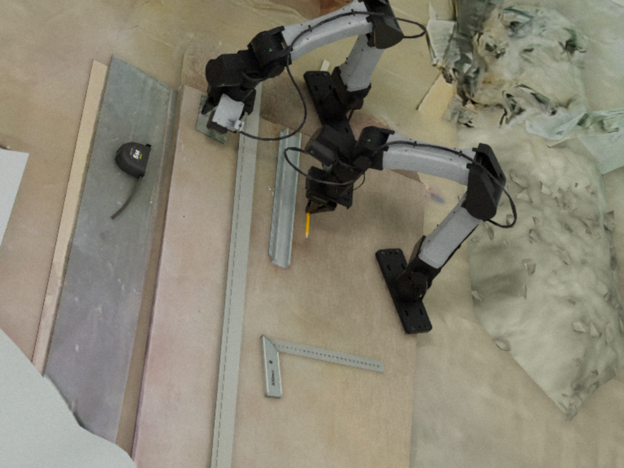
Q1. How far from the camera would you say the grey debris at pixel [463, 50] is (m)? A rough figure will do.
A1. 5.0m.

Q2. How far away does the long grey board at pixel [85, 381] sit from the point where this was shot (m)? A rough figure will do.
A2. 4.0m.

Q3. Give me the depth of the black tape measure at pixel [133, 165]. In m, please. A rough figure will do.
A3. 4.3m.

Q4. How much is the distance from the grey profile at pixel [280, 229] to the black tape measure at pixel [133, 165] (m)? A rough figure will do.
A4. 0.3m.

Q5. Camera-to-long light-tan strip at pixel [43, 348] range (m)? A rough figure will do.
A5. 4.0m.

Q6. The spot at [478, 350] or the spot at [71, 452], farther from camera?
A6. The spot at [478, 350].

